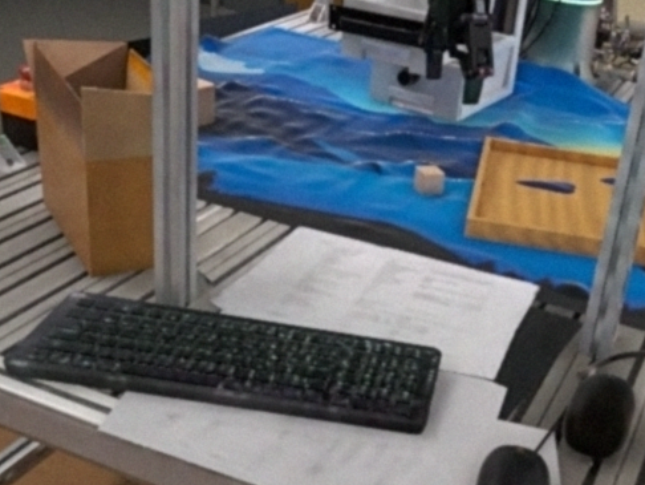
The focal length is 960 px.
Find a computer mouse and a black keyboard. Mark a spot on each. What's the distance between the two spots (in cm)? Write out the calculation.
Computer mouse: pixel (518, 472), depth ≈ 74.3 cm
Black keyboard: pixel (296, 388), depth ≈ 83.5 cm
Difference in the image plane ≈ 19.3 cm
Depth difference = 83.5 - 74.3 = 9.2 cm
Straight-line distance = √(difference in the image plane² + depth difference²) = √(19.3² + 9.2²) = 21.4 cm
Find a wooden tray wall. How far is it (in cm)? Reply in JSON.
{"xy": [491, 226], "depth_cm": 118.0}
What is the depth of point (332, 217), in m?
1.198
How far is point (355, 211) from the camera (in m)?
1.220
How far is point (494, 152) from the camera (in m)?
1.452
